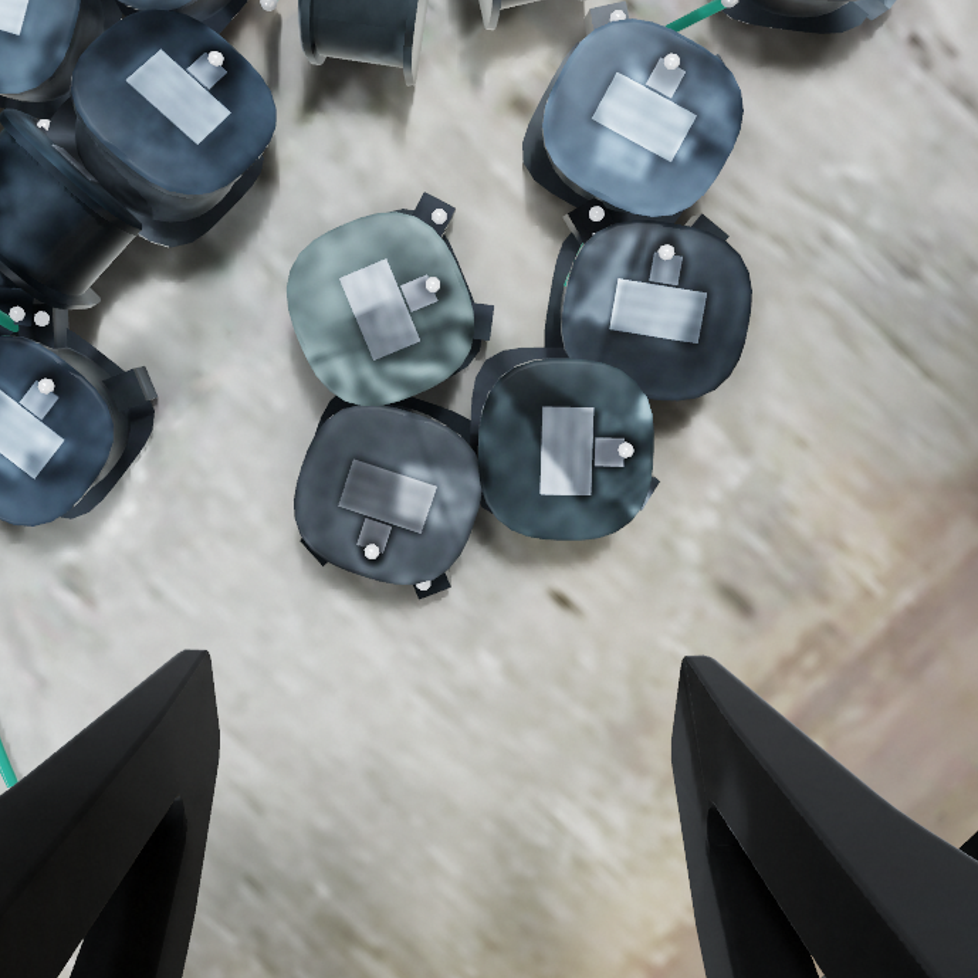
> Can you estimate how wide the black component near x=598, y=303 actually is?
Edge to edge, the black component near x=598, y=303 spans 4.0 cm.
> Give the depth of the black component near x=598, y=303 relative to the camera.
From the lens, the black component near x=598, y=303 is about 18.9 cm away.
